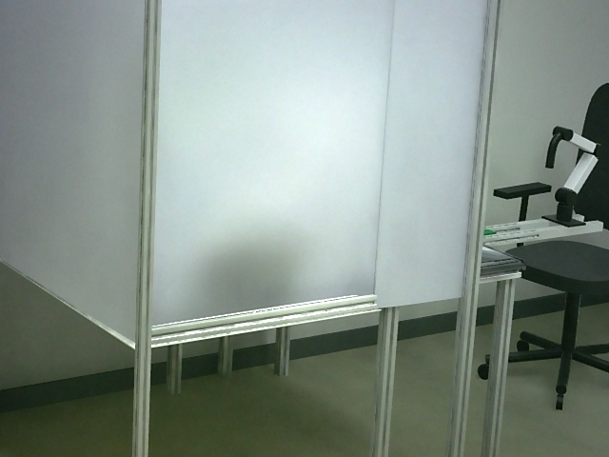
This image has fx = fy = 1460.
Query: What's the length of the vector from the spot at (389,340) to the spot at (464,363) (m)?
Result: around 0.26 m
Query: Range to the spot at (152,268) (m)?
Result: around 3.53 m
Query: closer one? the spot at (99,322) / the spot at (540,236)
Result: the spot at (99,322)
Query: From this vantage point, how far off is the spot at (389,340) (m)?
Result: around 4.09 m
Query: How far do you reckon the spot at (540,236) is from the spot at (551,157) (m)?
Result: around 0.26 m
Query: Looking at this photo, what's the depth of the spot at (464,363) (m)?
Result: around 4.21 m
Query: what depth is the spot at (551,157) at
I need it in m.
Result: around 4.70 m
Query: How far from the spot at (152,268) is the spot at (99,322) (m)?
Result: around 0.35 m
